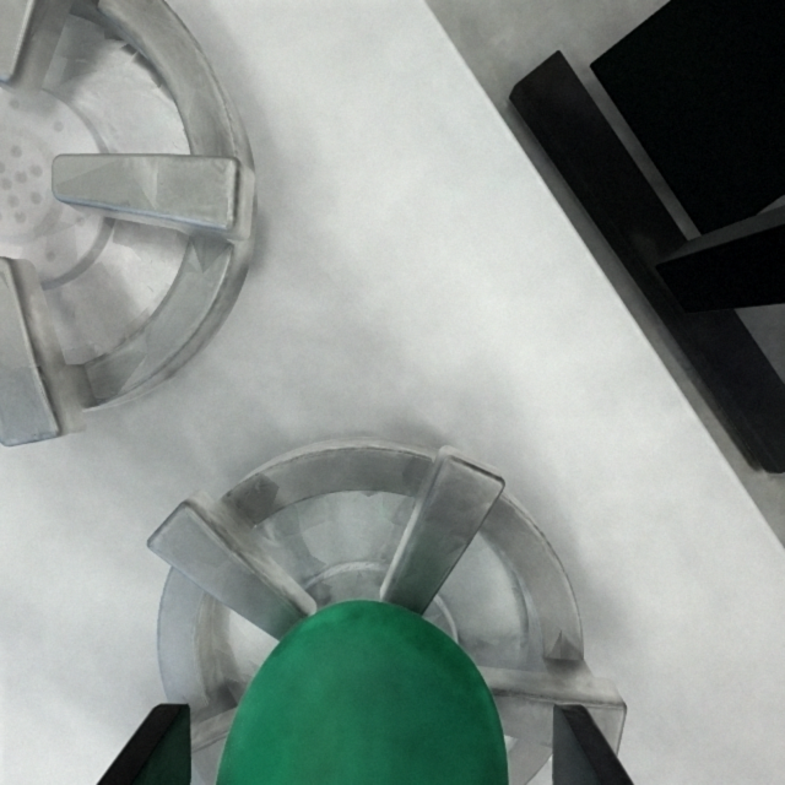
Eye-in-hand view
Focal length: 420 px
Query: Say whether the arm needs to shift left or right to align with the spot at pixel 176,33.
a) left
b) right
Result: a) left
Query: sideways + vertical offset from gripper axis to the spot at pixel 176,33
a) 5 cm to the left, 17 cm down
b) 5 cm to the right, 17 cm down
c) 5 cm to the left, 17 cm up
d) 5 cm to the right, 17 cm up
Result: c) 5 cm to the left, 17 cm up
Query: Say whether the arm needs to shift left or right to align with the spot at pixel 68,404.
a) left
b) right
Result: a) left
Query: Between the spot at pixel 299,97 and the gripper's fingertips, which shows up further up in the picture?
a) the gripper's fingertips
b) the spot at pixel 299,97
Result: b) the spot at pixel 299,97
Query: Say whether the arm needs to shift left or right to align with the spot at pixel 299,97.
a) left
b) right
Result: a) left
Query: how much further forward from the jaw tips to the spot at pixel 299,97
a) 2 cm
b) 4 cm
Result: a) 2 cm
